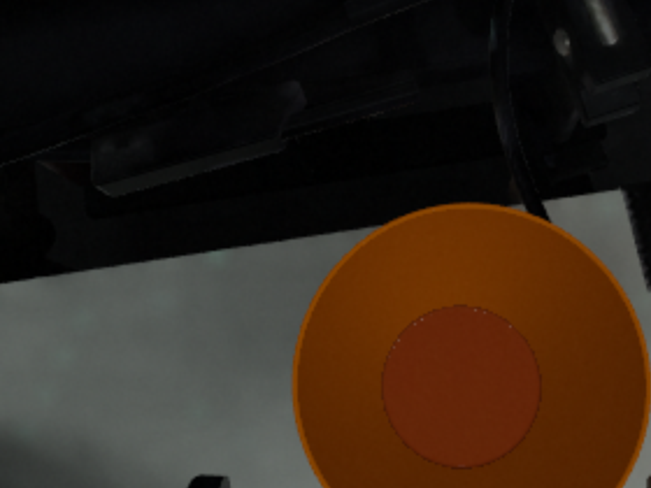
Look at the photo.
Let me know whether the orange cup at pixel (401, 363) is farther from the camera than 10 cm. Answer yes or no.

Yes.

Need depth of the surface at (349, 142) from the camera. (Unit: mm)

The surface at (349, 142) sits 903 mm from the camera.

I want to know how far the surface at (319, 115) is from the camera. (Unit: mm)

The range from the camera to the surface at (319, 115) is 238 mm.

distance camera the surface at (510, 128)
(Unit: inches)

The range from the camera to the surface at (510, 128) is 8.2 in.

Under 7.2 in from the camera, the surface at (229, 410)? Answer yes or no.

No.

